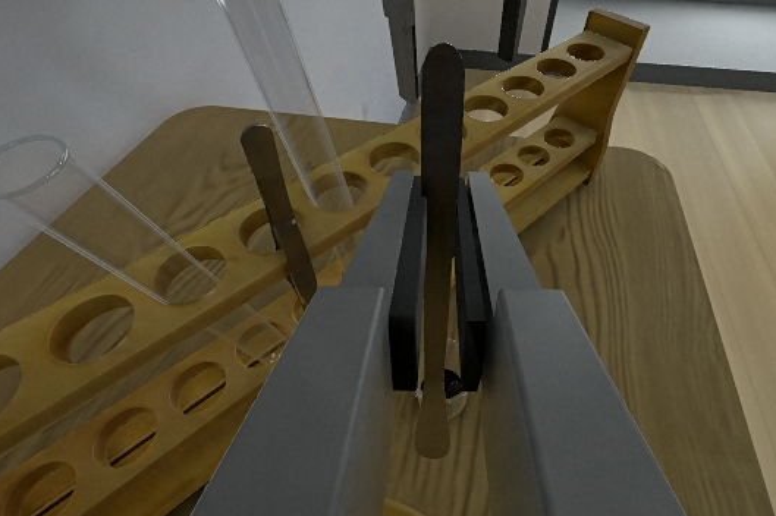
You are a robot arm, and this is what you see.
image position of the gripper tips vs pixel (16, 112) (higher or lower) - lower
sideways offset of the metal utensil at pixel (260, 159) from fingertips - left 2 inches
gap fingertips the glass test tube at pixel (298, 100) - 4 inches
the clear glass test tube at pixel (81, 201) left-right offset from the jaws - left 4 inches
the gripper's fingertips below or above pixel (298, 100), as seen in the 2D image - below
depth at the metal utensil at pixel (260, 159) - 5 inches
